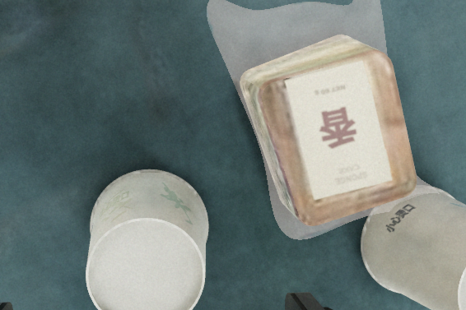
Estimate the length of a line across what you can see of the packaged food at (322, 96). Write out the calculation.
Real span ≈ 12.6 cm
Opposite edges: (291, 3), (363, 216)
Span in pixels = √((363 - 291)² + (216 - 3)²) = 225 px
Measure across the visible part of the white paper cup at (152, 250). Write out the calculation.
Real span ≈ 5.1 cm
Opposite edges: (89, 246), (205, 254)
Span in pixels = √((205 - 89)² + (254 - 246)²) = 116 px
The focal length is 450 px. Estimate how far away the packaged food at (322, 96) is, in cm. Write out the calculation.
Depth = focal length · real span / span in pixels = 450 · 12.6 / 225 = 25.2 cm
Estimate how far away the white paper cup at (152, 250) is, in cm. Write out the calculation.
Depth = focal length · real span / span in pixels = 450 · 5.1 / 116 = 19.8 cm
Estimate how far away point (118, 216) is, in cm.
20.3
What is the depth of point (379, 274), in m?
0.28
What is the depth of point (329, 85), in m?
0.24
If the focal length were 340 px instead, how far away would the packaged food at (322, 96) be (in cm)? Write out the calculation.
Depth = focal length · real span / span in pixels = 340 · 12.6 / 225 = 19.0 cm
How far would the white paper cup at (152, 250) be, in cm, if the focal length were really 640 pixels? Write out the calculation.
Depth = focal length · real span / span in pixels = 640 · 5.1 / 116 = 28.1 cm
